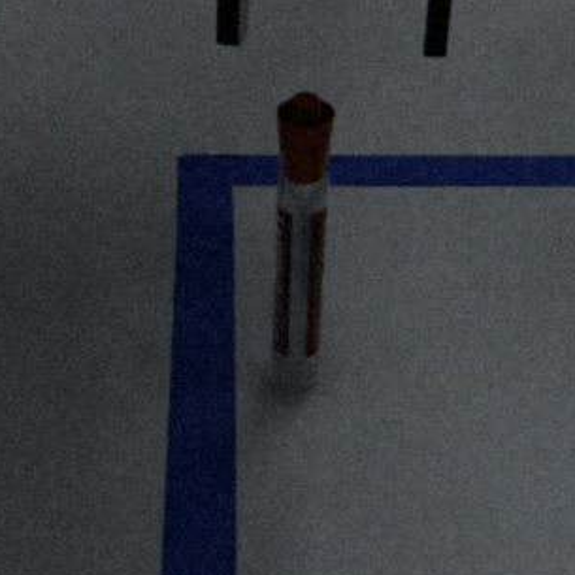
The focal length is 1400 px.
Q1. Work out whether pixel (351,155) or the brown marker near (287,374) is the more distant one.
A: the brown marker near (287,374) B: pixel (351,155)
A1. B

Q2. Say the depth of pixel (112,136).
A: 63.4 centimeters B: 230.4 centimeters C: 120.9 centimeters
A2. A

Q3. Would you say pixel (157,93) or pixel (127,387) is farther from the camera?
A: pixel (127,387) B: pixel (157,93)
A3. B

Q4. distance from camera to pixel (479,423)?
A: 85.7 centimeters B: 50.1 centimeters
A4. B

